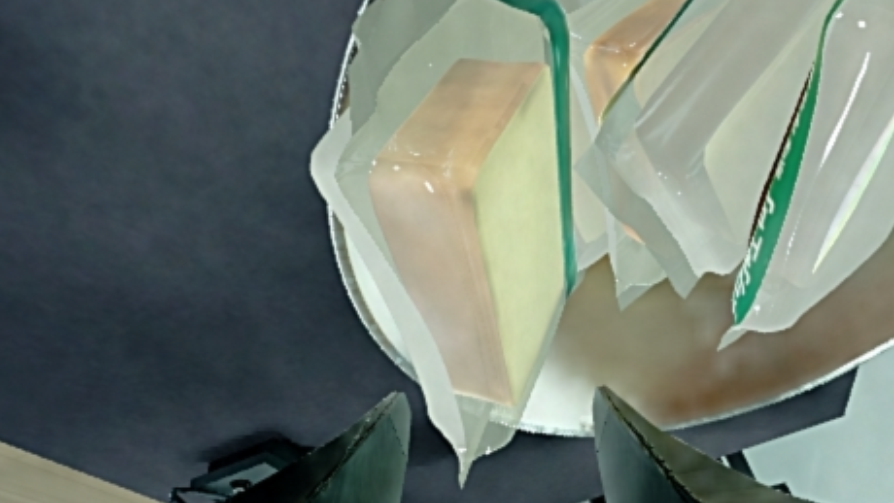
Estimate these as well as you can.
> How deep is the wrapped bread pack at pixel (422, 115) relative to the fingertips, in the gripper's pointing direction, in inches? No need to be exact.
1 in
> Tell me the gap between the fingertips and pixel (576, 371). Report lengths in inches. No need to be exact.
6 in
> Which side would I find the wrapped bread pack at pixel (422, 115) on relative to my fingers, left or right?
Left
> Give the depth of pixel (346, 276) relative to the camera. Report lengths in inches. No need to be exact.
7 in
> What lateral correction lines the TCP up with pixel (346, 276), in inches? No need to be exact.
2 in left
